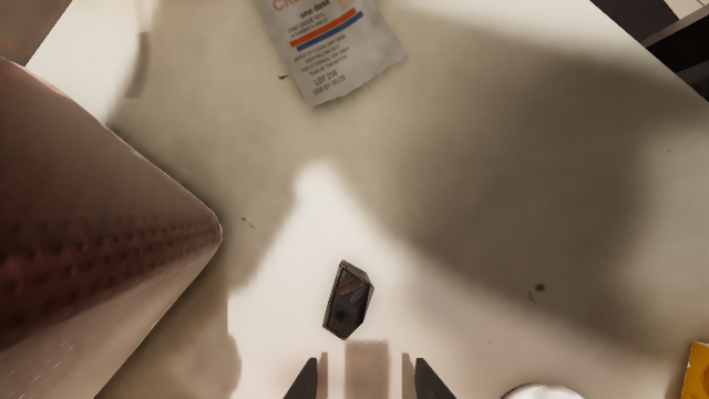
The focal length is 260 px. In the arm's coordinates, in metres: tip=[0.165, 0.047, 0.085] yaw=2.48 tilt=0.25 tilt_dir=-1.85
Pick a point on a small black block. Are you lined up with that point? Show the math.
Small black block: at (345, 321)
Spot straight below the gripper: (369, 322)
Gap right in the picture ≈ -0.013 m
Gap up in the picture ≈ 0.005 m
Picture right, in the arm's axes = (cos(yaw), sin(yaw)) = (cos(2.48), sin(2.48)) = (-0.789, 0.614)
Picture up, in the arm's axes = (-sin(yaw), cos(yaw)) = (-0.614, -0.789)
Move = gap right * picture right + gap up * picture up = -0.013 * (-0.789, 0.614) + 0.005 * (-0.614, -0.789) = (0.007, -0.012) m
Target = tip + move = (0.165, 0.047) + (0.007, -0.012) = (0.172, 0.035) m
Length of the move = sqrt(0.007^2 + (-0.012)^2) = 0.014 m
Lined up (within 0.02 m)? 0.014 < 0.02, so yes
